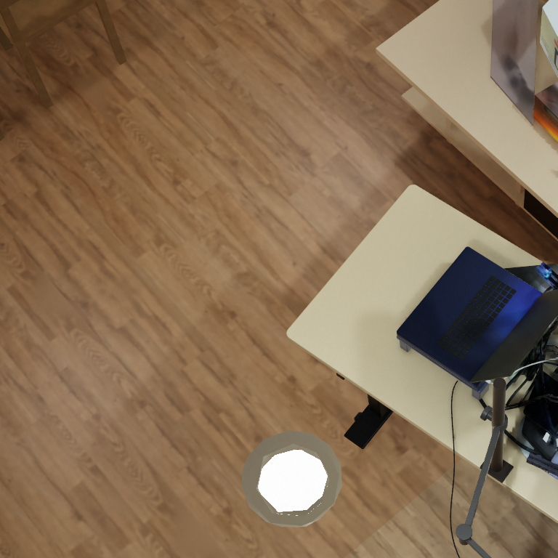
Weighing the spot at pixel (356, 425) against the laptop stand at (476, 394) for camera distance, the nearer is the laptop stand at (476, 394).
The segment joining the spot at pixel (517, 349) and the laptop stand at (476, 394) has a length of 26 cm.
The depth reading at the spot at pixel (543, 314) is 418 cm.
